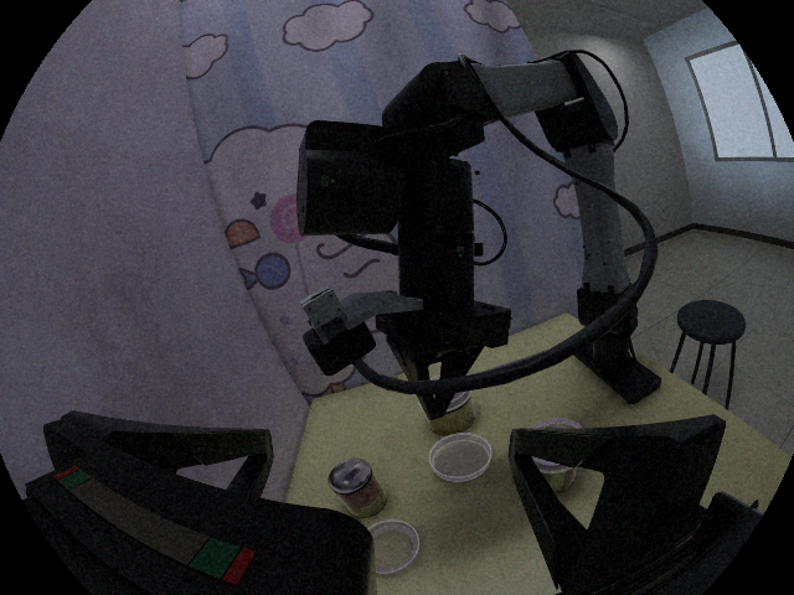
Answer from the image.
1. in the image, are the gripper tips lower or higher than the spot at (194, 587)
higher
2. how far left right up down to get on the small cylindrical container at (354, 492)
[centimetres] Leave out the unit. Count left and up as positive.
(4.6, -15.6)
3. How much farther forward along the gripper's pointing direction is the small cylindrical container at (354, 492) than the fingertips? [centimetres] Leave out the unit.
18.2
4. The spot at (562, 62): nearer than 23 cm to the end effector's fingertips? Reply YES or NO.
NO
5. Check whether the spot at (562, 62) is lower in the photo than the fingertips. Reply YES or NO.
NO
